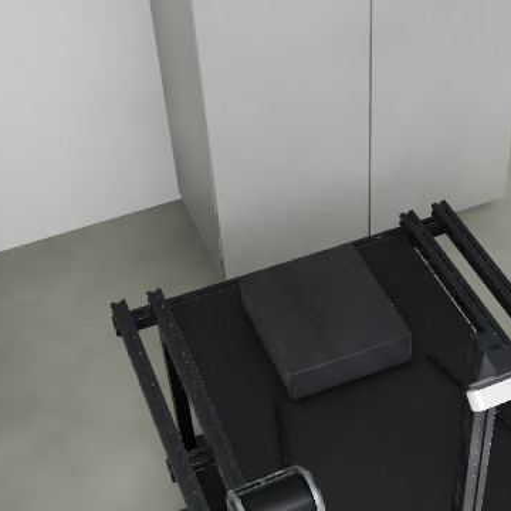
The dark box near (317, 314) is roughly 0.24 m across.
